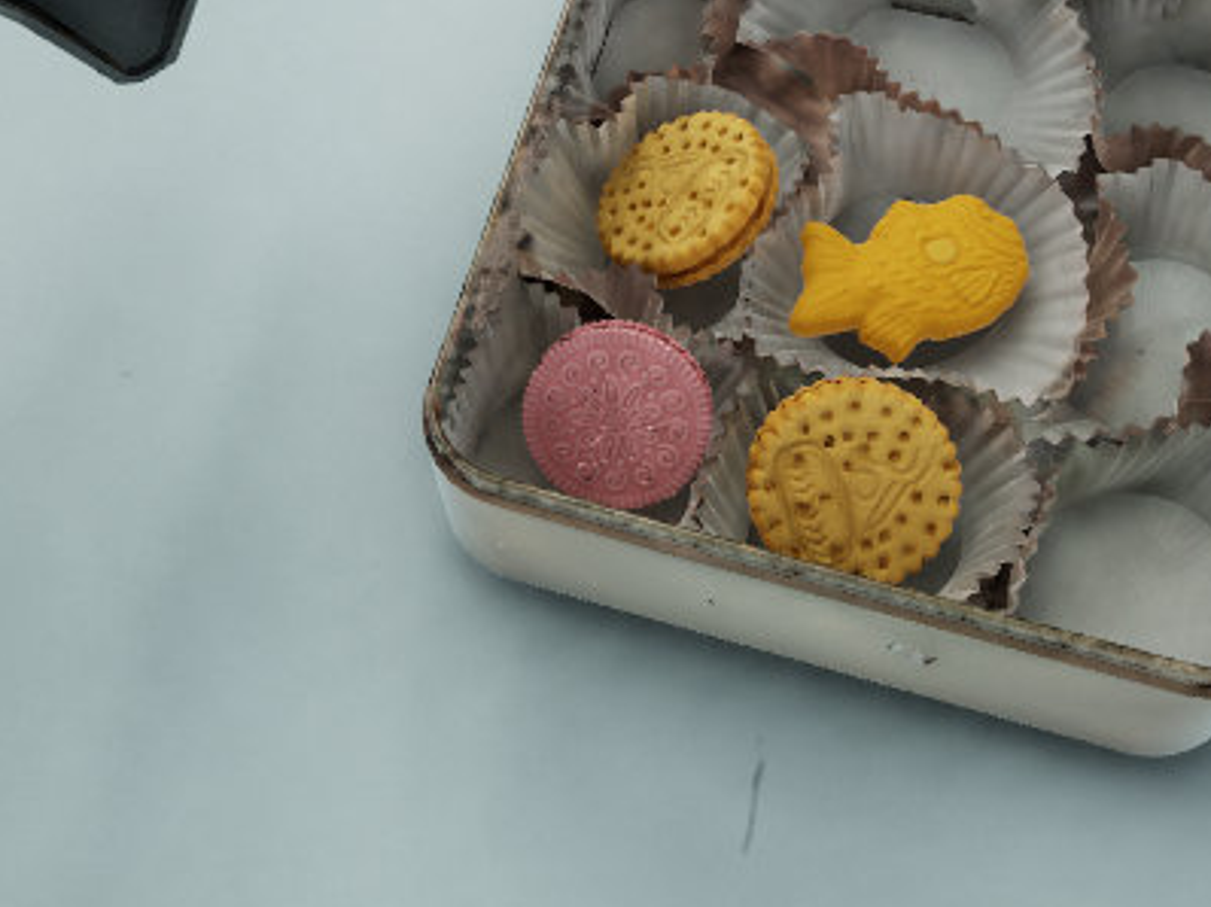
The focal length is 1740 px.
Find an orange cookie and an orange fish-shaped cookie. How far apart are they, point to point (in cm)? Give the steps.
Orange cookie: at (841, 442), depth ≈ 38.9 cm
Orange fish-shaped cookie: at (908, 260), depth ≈ 41.9 cm
Gap across the image ≈ 4.5 cm
Depth gap = 41.9 - 38.9 = 3.0 cm
Distance = sqrt(gap across the image^2 + depth gap^2) = sqrt(4.5^2 + 3.0^2) = 5.4 cm
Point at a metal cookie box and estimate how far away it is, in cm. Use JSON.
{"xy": [1060, 677], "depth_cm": 35.1}
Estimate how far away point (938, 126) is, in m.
0.44
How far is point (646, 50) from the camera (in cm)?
48.2
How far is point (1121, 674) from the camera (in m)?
0.34
